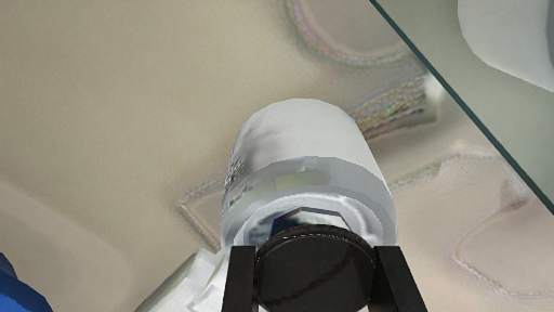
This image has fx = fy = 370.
1. In this image, which is closer: the point at (26,191) or the point at (338,20)?
the point at (338,20)
2. What's the depth to the point at (453,192)? Roughly is fine. Write numbers in words.
six inches
3. please estimate depth for the point at (195,215)
Roughly is fine. Write numbers in words.
seven inches
4. How far away does the point at (118,48) sit from the point where this was shot? Roughly is fine. Write numbers in words.
five inches
5. Between the point at (401,297) and the point at (196,163), what's closest to the camera?
the point at (401,297)
